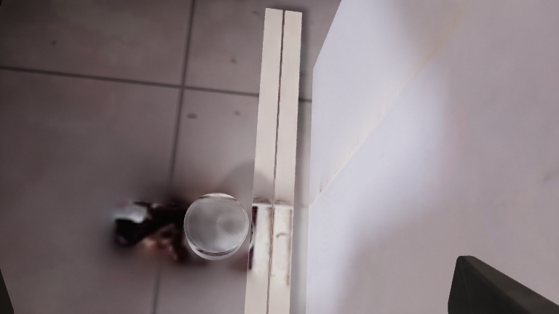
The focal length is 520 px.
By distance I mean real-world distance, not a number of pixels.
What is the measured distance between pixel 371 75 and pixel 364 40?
72 millimetres

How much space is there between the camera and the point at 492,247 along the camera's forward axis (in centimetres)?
32.0

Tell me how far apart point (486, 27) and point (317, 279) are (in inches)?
21.40

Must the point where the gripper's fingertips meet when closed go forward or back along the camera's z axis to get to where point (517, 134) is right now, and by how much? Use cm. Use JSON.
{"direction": "forward", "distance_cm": 20.0}

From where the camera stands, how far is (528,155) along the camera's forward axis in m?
0.293

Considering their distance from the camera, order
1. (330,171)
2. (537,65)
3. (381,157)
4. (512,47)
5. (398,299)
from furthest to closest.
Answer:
(330,171) > (381,157) > (398,299) > (512,47) > (537,65)

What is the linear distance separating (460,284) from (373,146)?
49.6cm

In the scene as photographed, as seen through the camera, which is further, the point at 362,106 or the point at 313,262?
the point at 313,262

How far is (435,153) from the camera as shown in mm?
417

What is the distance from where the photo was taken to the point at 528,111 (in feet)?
0.974

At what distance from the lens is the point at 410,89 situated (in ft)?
1.595

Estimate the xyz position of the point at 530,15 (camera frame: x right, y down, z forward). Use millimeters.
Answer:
(146, -83, 304)

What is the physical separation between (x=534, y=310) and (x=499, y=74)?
288mm

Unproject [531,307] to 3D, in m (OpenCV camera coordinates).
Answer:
(0.036, 0.022, 0.074)

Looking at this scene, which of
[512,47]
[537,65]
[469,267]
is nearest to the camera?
[469,267]

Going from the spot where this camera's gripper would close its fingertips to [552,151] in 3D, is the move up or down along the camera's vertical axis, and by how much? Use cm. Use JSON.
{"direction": "up", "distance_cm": 2.9}

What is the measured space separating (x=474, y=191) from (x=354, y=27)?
43.6cm

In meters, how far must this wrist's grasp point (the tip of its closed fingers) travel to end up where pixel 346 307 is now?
0.558

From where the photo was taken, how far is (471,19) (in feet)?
1.238

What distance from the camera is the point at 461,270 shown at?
98 millimetres

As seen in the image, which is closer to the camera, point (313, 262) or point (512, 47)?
point (512, 47)

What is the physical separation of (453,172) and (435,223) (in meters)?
0.047

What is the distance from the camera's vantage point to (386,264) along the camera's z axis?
0.505m

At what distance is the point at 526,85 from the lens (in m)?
0.301

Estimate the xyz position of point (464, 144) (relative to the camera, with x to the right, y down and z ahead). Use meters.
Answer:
(0.131, -0.009, 0.370)

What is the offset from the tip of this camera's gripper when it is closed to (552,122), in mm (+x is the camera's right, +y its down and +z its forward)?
(154, -44, 170)

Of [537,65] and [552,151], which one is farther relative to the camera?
[537,65]
